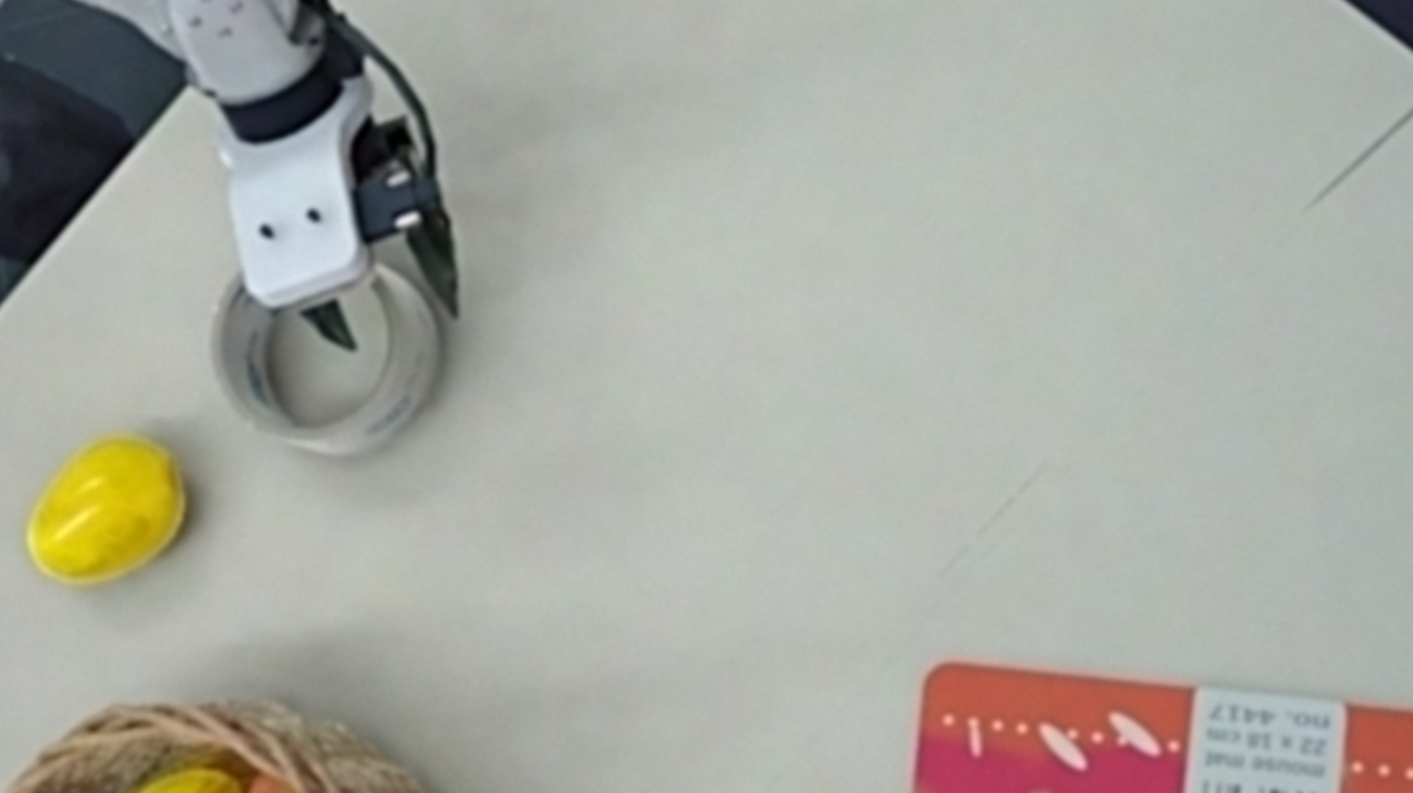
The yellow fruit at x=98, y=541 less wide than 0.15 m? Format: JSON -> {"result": true}
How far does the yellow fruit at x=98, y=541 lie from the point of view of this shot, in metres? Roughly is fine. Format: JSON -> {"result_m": 1.3}
